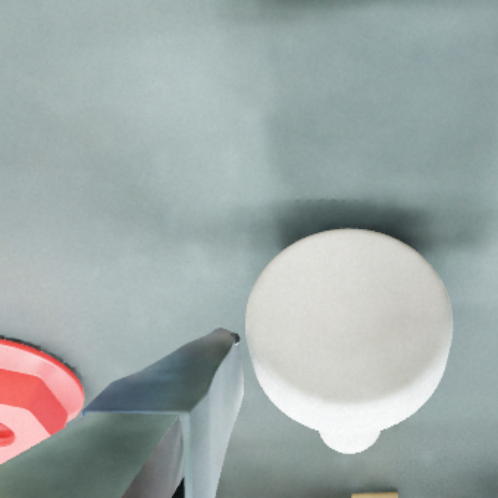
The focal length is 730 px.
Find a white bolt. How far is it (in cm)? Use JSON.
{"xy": [384, 328], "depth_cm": 11.6}
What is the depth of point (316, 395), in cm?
11.0
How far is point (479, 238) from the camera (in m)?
0.132
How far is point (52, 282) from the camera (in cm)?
14.0
